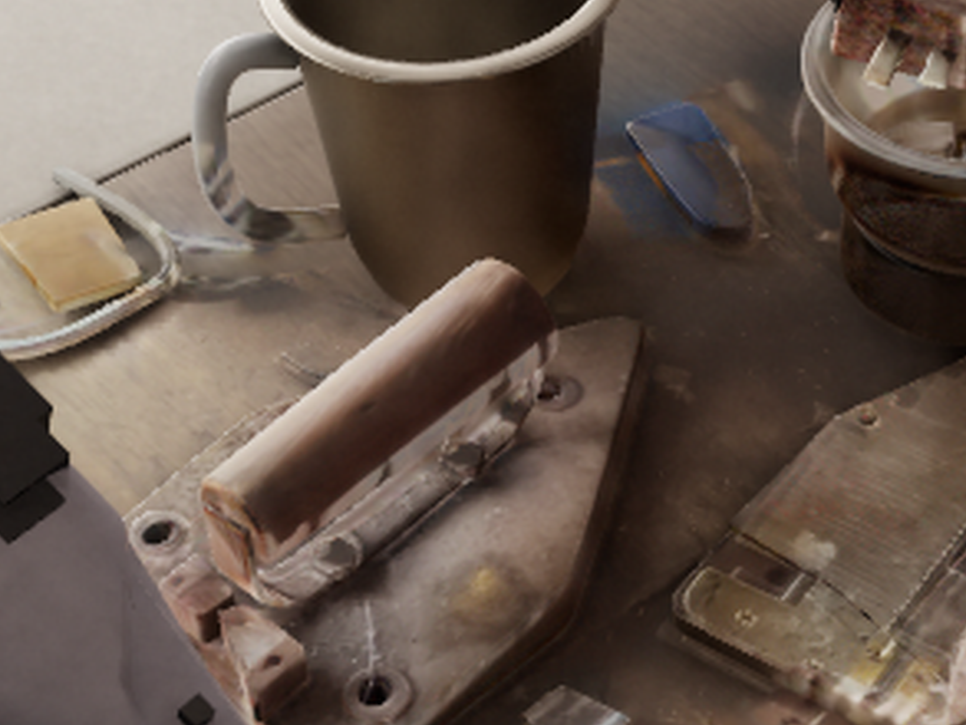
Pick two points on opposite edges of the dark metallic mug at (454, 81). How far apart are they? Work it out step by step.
Real span: about 14.4 cm
Opposite edges: (224, 40), (596, 107)
Span in the image = sqrt((596 - 224)^2 + (107 - 40)^2) = 378 px
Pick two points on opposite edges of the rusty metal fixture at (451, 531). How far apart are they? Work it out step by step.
Real span: about 12.5 cm
Opposite edges: (330, 378), (543, 648)
Span in the image = sqrt((543 - 330)^2 + (648 - 378)^2) = 344 px
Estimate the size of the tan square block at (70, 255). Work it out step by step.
Real span: about 4.1 cm
Opposite edges: (23, 271), (118, 240)
Span in the image = sqrt((118 - 23)^2 + (271 - 240)^2) = 100 px
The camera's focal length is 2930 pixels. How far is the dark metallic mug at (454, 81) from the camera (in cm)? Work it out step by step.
Depth = focal length * real span / span in the image = 2930 * 14.4 / 378 = 111.6 cm
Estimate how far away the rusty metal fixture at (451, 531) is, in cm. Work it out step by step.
Depth = focal length * real span / span in the image = 2930 * 12.5 / 344 = 106.5 cm
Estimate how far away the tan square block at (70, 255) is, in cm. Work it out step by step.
Depth = focal length * real span / span in the image = 2930 * 4.1 / 100 = 120.1 cm
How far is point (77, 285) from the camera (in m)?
1.203
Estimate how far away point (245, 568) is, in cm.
100.3
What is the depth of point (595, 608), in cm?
106.2
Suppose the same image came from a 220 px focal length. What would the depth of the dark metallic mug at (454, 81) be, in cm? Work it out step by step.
Depth = focal length * real span / span in the image = 220 * 14.4 / 378 = 8.4 cm
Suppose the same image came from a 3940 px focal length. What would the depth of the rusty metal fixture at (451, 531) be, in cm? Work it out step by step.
Depth = focal length * real span / span in the image = 3940 * 12.5 / 344 = 143.2 cm
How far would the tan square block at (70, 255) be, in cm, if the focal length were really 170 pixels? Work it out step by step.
Depth = focal length * real span / span in the image = 170 * 4.1 / 100 = 7.0 cm
